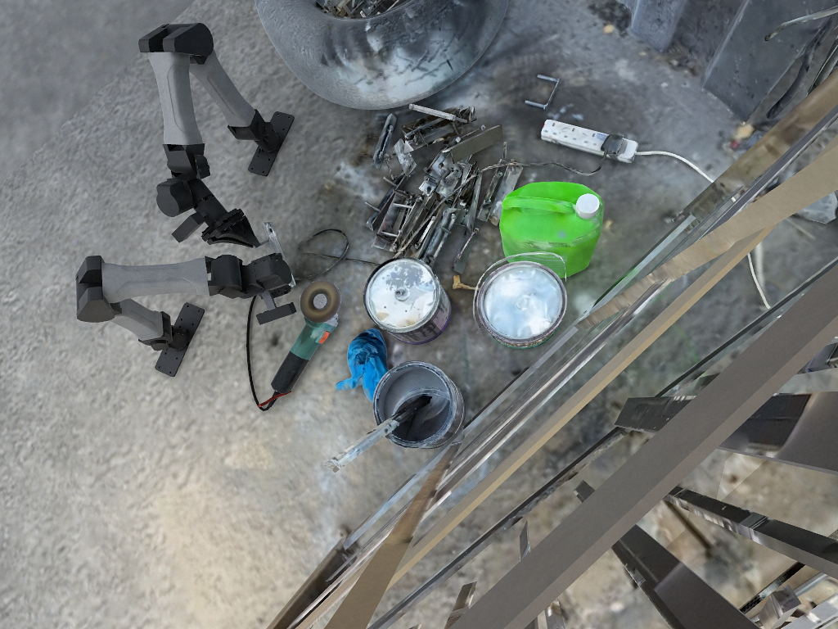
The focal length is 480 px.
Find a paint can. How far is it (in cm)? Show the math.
Pixel: (533, 340)
Opposite edges: (491, 334), (554, 272)
Apparent size = sqrt((554 - 491)^2 + (334 - 272)^2) = 88 px
Real size: about 17.6 cm
Depth = focal length * real size / apparent size = 480 * 17.6 / 88 = 96.0 cm
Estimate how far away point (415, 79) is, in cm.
119.1
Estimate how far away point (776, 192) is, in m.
0.298
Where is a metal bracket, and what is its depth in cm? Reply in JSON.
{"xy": [420, 197], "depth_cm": 118.2}
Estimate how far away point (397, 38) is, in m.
1.101
